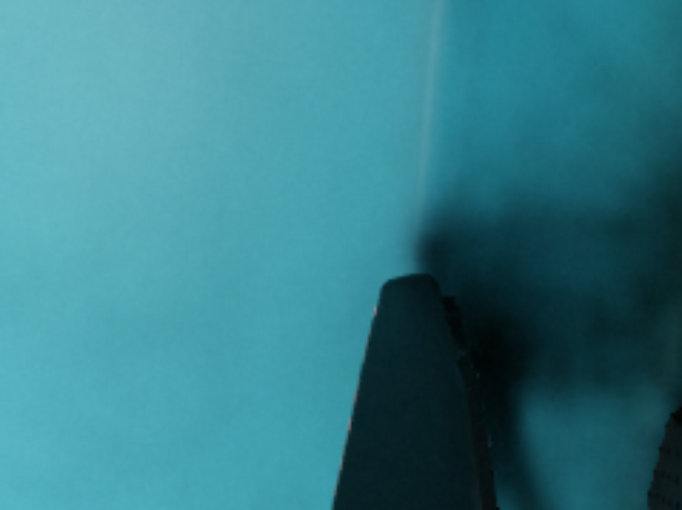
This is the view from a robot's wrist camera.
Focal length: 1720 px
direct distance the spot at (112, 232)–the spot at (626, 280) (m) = 0.040
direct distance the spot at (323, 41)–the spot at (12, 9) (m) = 0.019
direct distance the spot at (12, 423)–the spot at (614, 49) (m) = 0.067
